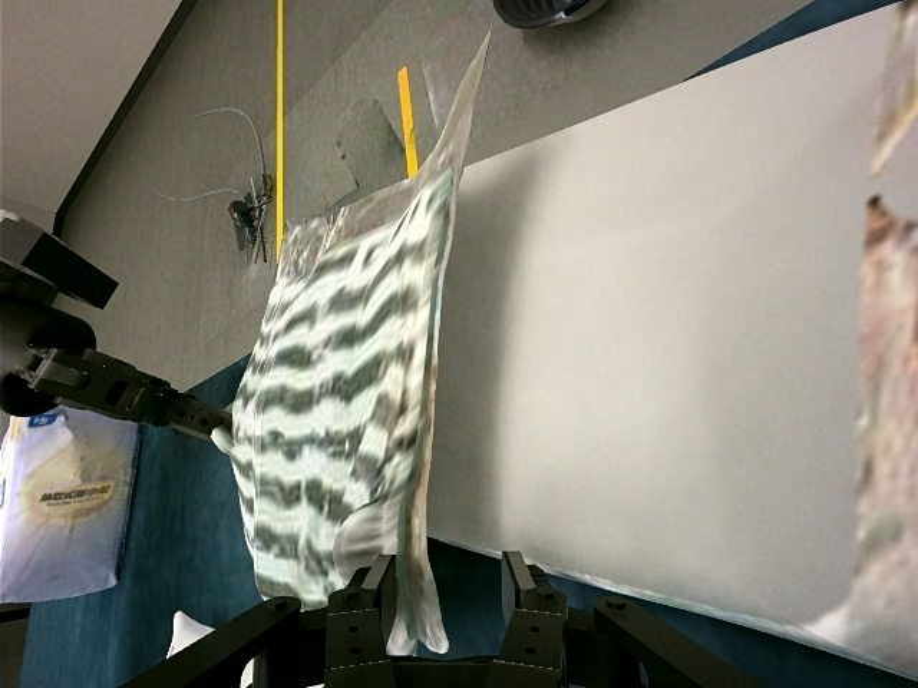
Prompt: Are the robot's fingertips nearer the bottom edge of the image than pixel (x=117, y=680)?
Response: no

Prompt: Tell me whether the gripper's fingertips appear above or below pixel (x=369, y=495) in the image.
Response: below

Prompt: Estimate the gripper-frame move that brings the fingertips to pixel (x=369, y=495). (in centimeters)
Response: left: 3.2; up: 2.9; forward: 1.0

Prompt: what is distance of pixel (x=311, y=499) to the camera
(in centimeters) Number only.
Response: 21.0

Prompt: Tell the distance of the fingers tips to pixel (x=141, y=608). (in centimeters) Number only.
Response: 44.9

